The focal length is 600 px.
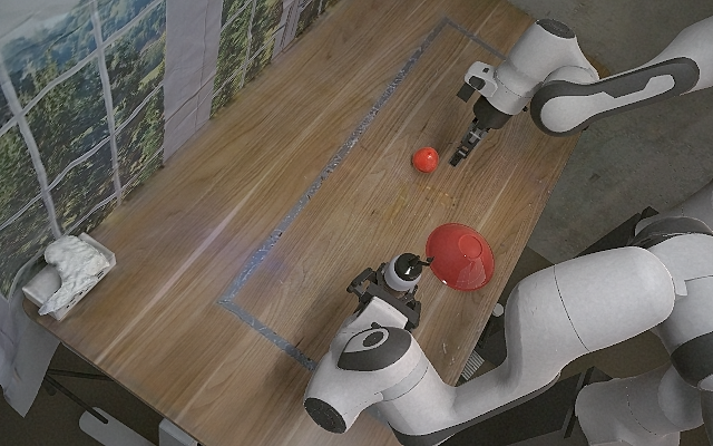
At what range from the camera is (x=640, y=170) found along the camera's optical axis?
1972 mm

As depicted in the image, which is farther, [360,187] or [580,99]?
[360,187]

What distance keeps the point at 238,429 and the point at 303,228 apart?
0.419 m

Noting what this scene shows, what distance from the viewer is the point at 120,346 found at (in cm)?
104.7

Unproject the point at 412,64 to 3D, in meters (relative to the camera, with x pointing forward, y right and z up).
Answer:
(1.566, 0.147, 0.414)

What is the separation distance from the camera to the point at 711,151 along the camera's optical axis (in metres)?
1.801

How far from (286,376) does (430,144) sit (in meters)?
0.665

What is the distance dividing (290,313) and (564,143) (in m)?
0.889

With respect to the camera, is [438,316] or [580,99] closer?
[580,99]

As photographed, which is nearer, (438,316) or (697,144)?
(438,316)

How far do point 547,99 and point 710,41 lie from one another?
0.251 metres

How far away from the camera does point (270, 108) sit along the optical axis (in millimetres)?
1372

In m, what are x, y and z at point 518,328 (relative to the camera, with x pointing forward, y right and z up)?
(0.710, 0.192, -0.125)

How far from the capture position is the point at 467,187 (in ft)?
4.679

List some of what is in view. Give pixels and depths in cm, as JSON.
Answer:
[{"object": "red bowl", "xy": [472, 262], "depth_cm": 127.2}, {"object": "round fruit", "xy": [426, 160], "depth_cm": 136.7}, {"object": "crumpled white cloth", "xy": [86, 258], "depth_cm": 103.0}]

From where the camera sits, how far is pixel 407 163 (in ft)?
4.625

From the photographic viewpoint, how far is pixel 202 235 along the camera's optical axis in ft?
3.883

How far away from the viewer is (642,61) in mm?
1722
